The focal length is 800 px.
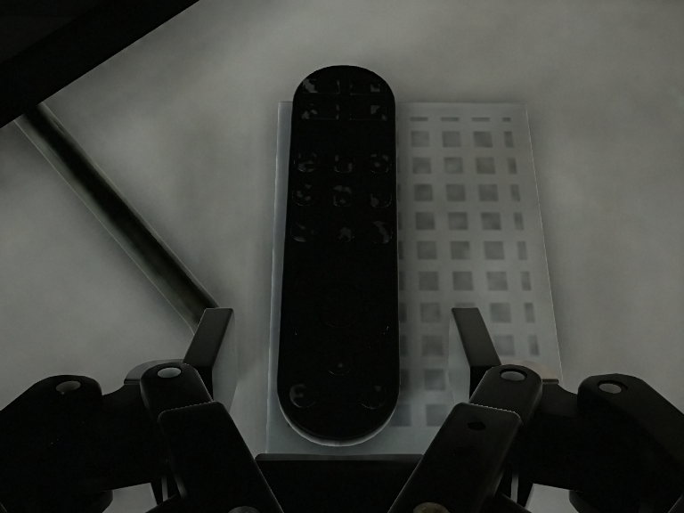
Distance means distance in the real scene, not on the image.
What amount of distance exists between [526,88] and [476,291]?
102 mm

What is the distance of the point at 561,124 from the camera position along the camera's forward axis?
11.74 inches

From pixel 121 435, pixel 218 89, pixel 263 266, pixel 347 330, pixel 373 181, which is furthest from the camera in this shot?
pixel 218 89

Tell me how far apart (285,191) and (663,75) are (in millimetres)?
159

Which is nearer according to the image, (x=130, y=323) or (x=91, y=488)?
(x=91, y=488)

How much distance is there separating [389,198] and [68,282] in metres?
0.111

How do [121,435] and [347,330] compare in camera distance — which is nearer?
[121,435]

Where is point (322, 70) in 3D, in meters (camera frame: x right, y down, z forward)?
(-0.006, -0.061, 0.261)

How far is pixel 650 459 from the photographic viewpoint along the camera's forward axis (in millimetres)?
137

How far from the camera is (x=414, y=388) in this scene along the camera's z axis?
229 mm

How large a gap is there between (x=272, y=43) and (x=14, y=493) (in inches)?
8.61

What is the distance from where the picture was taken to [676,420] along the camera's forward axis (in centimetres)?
14.3

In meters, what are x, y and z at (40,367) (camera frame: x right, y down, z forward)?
(-0.095, 0.035, 0.252)

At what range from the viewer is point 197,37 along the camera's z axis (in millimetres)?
313

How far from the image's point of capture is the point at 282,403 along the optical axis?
211 millimetres

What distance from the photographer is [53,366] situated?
0.252 meters

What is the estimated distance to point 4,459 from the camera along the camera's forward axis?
0.132 metres
